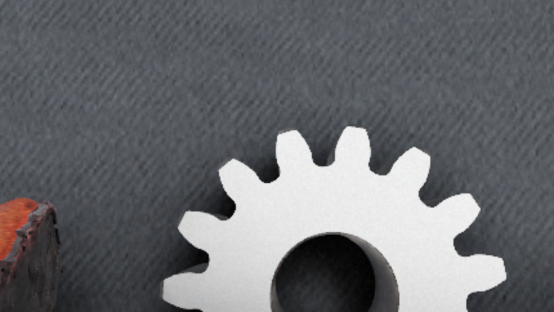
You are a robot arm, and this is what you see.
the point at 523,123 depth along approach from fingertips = 35 millimetres.
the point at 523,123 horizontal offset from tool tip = Right: 28 millimetres.
